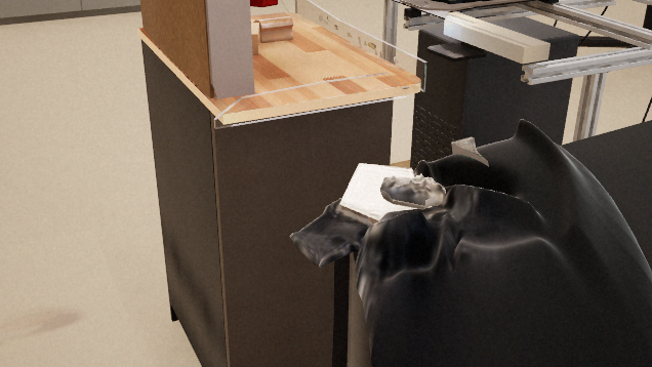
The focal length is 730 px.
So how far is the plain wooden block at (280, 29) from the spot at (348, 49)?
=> 105 millimeters
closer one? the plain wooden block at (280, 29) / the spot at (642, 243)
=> the spot at (642, 243)
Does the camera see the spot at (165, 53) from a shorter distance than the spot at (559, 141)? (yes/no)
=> yes
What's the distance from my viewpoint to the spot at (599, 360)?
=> 437 millimeters
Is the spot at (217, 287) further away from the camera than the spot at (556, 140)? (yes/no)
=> no
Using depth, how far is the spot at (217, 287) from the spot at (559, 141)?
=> 784 millimeters
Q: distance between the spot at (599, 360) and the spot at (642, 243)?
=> 191 millimeters
